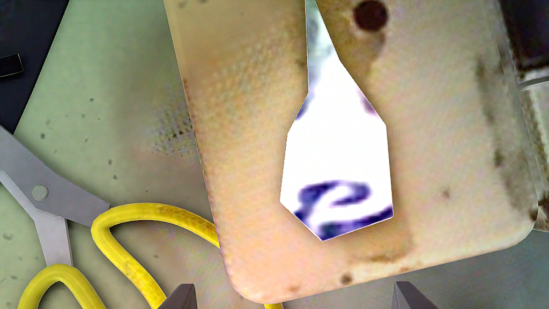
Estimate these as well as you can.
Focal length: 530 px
Query: which direction should the robot hand go, and how much, to face the spot at (x=205, y=129) straight on
Answer in m. Just the number. Positive means right and up.
Result: -0.023, +0.018
Query: In camera terms, does the TCP go up or down to point at the spot at (x=324, y=191)?
Result: up
Query: how far ahead along the gripper direction is the yellow handled scissors located at (x=79, y=204)
Answer in m. Just the number.
Result: 0.129
Query: In order to align with the yellow handled scissors located at (x=79, y=204), should the arm translate left or right?
Result: left
Query: Tool tip moves 0.035 metres along its heading. Still short of the spot at (x=205, y=129) afterwards?
Result: Yes
Query: what is distance of the spot at (x=305, y=255) to the camera
Answer in m. Just the number.
Result: 0.140
Query: how far till the fingertips are even with the spot at (x=324, y=191)
Answer in m. Just the number.
Result: 0.025
